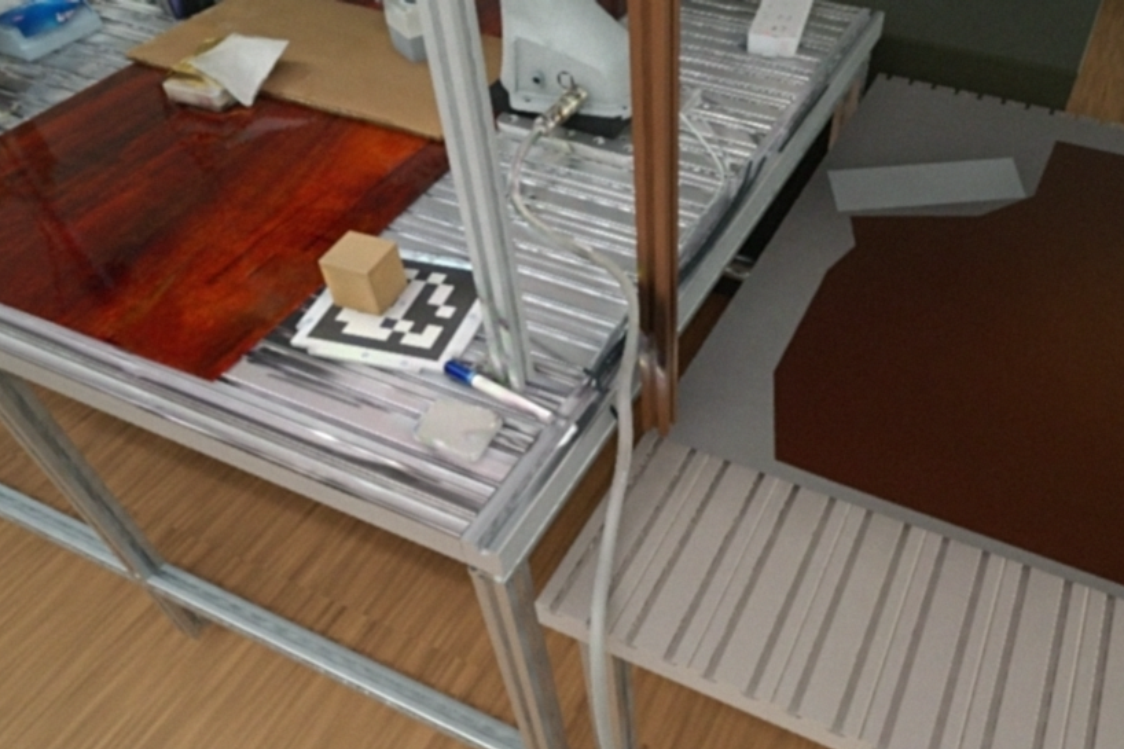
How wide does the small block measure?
The span of the small block from edge to edge is 9.5 cm.
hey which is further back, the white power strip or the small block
From the camera's viewpoint, the farther of the white power strip and the small block is the white power strip.
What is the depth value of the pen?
From the look of it, the pen is 83.8 cm from the camera.
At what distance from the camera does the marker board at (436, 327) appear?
From the viewpoint of this photo, the marker board at (436, 327) is 93.1 cm away.
